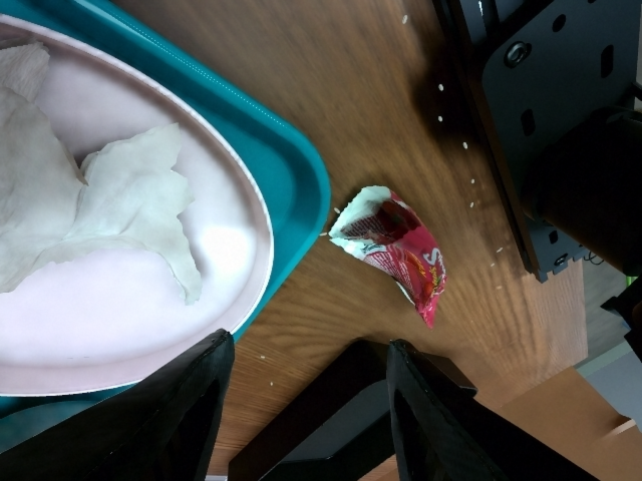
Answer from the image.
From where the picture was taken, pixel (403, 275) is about 222 mm away.
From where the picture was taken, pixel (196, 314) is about 196 mm away.
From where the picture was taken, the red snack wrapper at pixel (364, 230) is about 207 mm away.
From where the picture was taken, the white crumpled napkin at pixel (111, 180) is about 120 mm away.
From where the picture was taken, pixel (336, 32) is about 134 mm away.
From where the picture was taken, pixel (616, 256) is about 145 mm away.
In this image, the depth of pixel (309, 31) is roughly 130 mm.
